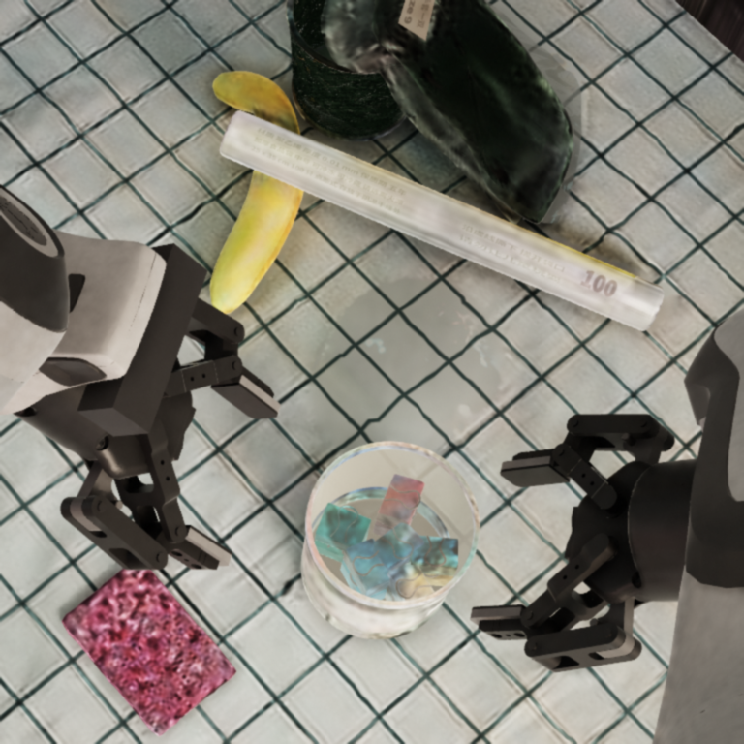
> Estimate the actual length of the pink rectangular block at (154,671).
A: 4 in
B: 8 in
A
> How far does the pink rectangular block at (154,671) sit from the yellow banana at (230,290)?
A: 10 in
B: 40 in
C: 20 in
A
> What distance is the yellow banana at (230,290) from the camera at?
A: 10 in
B: 42 in
C: 16 in
D: 26 in
B
> What distance is the pink rectangular block at (154,671) from the camera at?
A: 132 in
B: 39 in
C: 72 in
B
